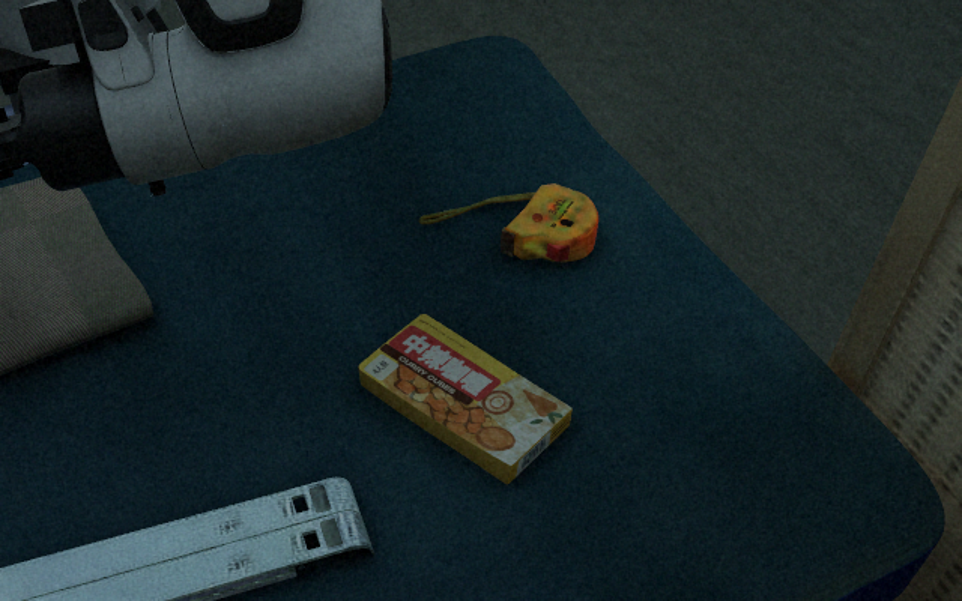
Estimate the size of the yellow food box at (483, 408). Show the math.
True span ≈ 15.6 cm
Opposite edges: (384, 342), (544, 449)
Apparent span = √((544 - 384)² + (449 - 342)²) = 192 px
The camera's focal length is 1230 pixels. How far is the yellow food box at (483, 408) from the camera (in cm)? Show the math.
Depth = focal length × true span / apparent span = 1230 × 15.6 / 192 = 99.9 cm
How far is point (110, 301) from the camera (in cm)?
99.0
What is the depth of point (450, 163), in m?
1.171
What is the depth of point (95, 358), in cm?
98.5
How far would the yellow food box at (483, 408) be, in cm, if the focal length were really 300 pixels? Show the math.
Depth = focal length × true span / apparent span = 300 × 15.6 / 192 = 24.4 cm
